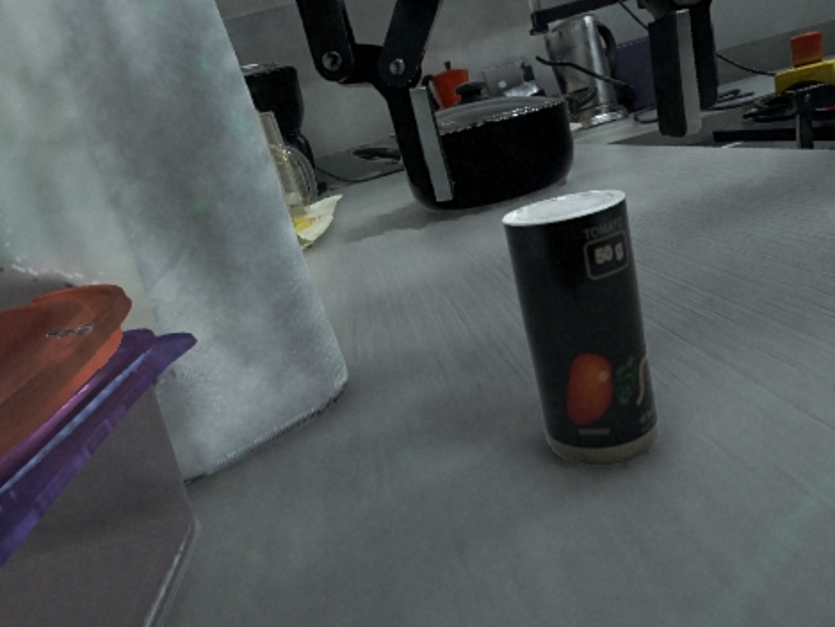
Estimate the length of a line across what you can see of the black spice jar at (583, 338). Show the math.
Physical span ≈ 3.9 cm
Endpoints: (528, 349), (644, 326)
Span in the image = √((644 - 528)² + (349 - 326)²) = 118 px
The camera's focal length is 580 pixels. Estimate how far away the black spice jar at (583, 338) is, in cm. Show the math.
Depth = focal length × physical span / span in the image = 580 × 3.9 / 118 = 19.2 cm
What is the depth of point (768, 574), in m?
0.147
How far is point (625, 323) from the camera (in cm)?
18.7
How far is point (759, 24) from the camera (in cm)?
172.9
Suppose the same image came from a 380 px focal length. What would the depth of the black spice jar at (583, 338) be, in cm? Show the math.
Depth = focal length × physical span / span in the image = 380 × 3.9 / 118 = 12.6 cm
